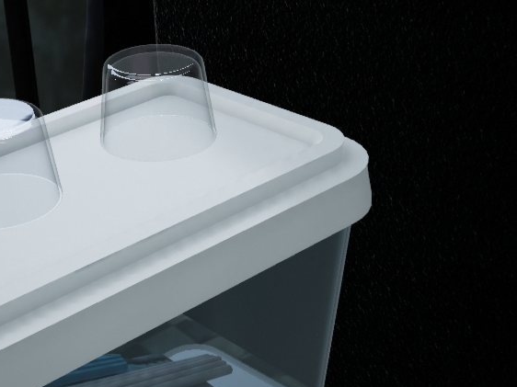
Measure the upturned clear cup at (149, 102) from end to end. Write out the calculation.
Real span: about 7.3 cm
Edges: (101, 102), (211, 102)
Span in pixels = 211 - 101 = 110 px
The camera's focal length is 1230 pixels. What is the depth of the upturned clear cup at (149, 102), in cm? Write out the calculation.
Distance = focal length * real span / span in pixels = 1230 * 7.3 / 110 = 81.6 cm
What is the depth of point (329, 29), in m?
0.922
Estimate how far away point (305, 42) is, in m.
0.947
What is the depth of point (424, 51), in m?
0.857
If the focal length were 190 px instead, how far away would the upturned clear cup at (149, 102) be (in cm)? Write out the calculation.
Distance = focal length * real span / span in pixels = 190 * 7.3 / 110 = 12.6 cm
